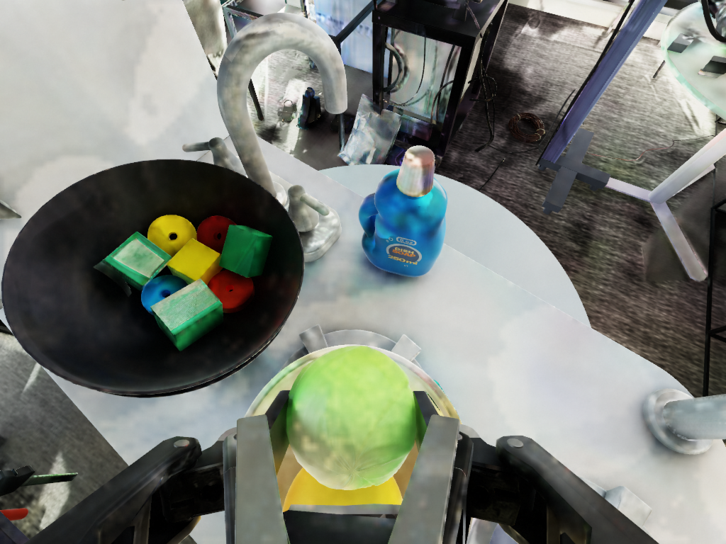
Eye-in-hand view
Prompt: Which of these is closer to the viewer: the green block at pixel <235, 256> or the toy cabbage at pixel <355, 392>?
Response: The toy cabbage

Prompt: Which object, pixel <622, 516> or the blue bottle at pixel <391, 236>, has more distance to the camera?
Response: The blue bottle at pixel <391, 236>

Prompt: Is pixel <227, 189> nearer than 190 millimetres to the camera or not?
Response: Nope

Prompt: Tell me the distance between the camera and pixel <334, 459>. Don't use digits.
Response: One hundred twenty-four millimetres

Prompt: Range to pixel <72, 329>? Don't use digits.
Response: Two hundred fourteen millimetres

Prompt: Which is the more faraway one, pixel <205, 154> or pixel <11, 158>?
Response: Pixel <205, 154>

